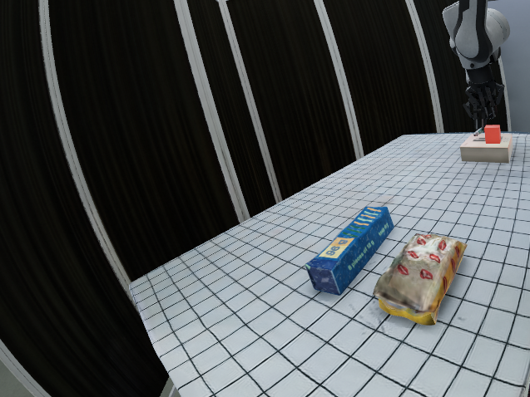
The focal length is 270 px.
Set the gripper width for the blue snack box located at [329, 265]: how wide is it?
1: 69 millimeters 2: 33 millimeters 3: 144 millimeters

1

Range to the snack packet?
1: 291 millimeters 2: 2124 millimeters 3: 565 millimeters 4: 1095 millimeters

1

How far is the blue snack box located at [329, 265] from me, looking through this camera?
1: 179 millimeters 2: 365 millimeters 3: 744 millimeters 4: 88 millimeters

2

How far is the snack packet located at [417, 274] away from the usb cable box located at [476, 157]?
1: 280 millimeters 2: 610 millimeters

2

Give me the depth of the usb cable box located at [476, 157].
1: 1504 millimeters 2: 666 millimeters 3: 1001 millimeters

2

